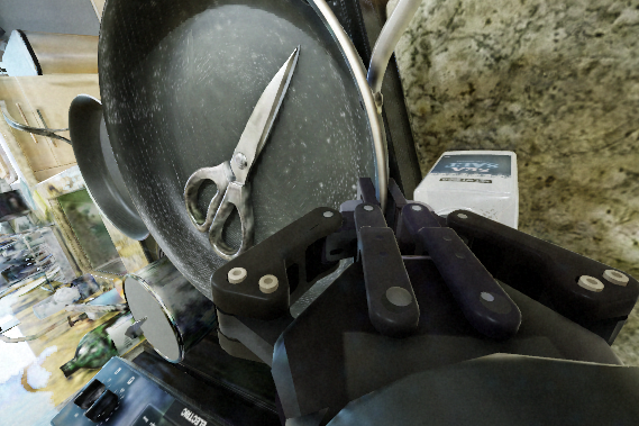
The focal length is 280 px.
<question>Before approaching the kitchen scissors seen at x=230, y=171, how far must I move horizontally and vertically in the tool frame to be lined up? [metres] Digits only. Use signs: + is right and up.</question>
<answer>(-0.110, -0.014)</answer>
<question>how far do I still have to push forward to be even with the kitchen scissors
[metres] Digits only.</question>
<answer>0.072</answer>
